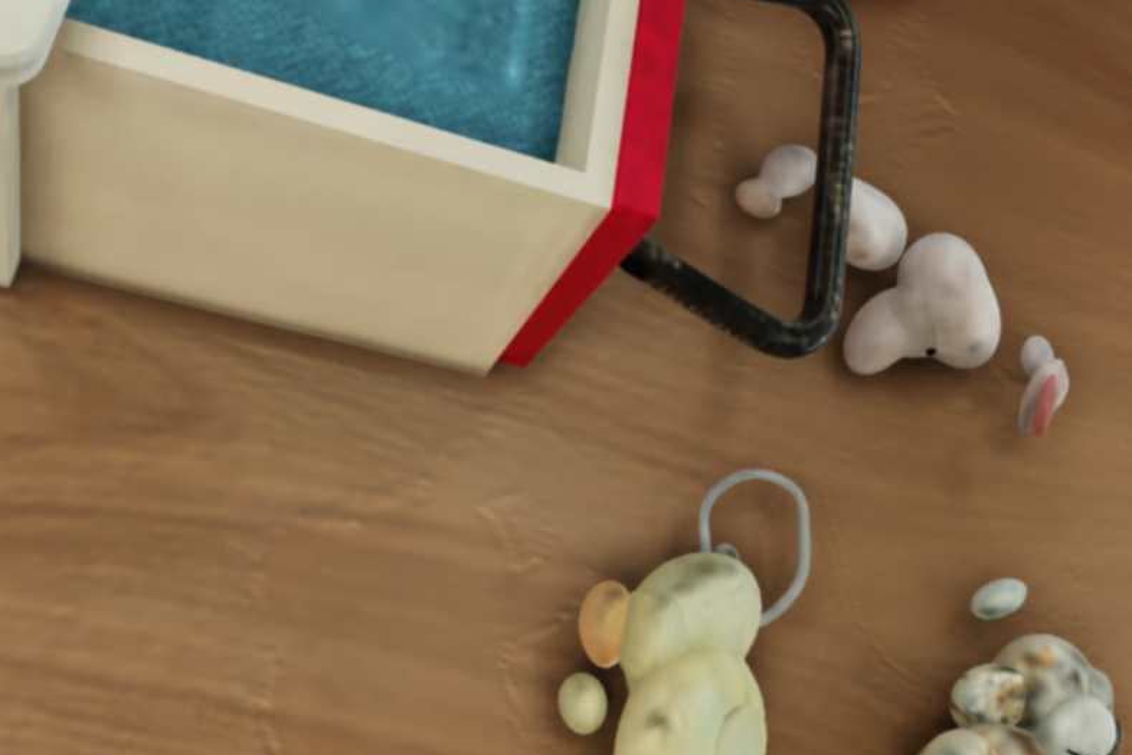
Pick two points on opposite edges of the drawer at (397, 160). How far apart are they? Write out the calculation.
Actual span ~ 18.2 cm
Edges: (20, 179), (855, 137)
Apparent span = sqrt((855 - 20)**2 + (179 - 137)**2) = 836 px
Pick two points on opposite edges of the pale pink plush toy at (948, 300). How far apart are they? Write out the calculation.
Actual span ~ 3.5 cm
Edges: (863, 306), (996, 298)
Apparent span = sqrt((996 - 863)**2 + (306 - 298)**2) = 133 px
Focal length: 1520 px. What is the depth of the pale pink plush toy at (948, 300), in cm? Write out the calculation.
Distance from the camera = focal length * actual span / apparent span = 1520 * 3.5 / 133 = 40.0 cm
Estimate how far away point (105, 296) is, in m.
0.322
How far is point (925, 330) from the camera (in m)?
0.384
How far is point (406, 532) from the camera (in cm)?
33.5
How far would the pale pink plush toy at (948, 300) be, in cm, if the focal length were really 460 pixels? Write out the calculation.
Distance from the camera = focal length * actual span / apparent span = 460 * 3.5 / 133 = 12.1 cm
